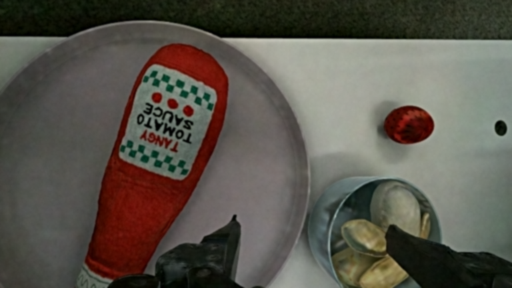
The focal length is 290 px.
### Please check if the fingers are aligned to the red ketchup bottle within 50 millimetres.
nope

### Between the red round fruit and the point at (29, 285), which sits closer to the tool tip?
It's the red round fruit.

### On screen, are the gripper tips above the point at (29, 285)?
Yep.

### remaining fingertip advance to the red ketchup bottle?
Something like 6 millimetres.

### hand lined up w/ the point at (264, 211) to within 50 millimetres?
yep

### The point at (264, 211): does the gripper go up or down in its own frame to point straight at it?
The gripper should go down.

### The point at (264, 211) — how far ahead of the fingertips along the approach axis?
92 millimetres forward.

